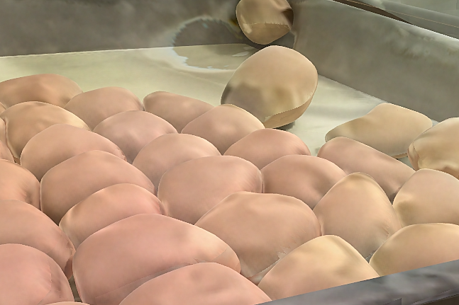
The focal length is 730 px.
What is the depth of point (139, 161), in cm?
22.6
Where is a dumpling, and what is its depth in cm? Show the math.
Location: (257, 88)
Opposite edges: (238, 66), (309, 105)
Size in pixels = sqrt((309 - 238)^2 + (105 - 66)^2) = 81 px
Real size: about 3.3 cm
Depth = focal length * real size / size in pixels = 730 * 3.3 / 81 = 29.7 cm
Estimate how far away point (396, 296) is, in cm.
13.0
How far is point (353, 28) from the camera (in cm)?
38.5
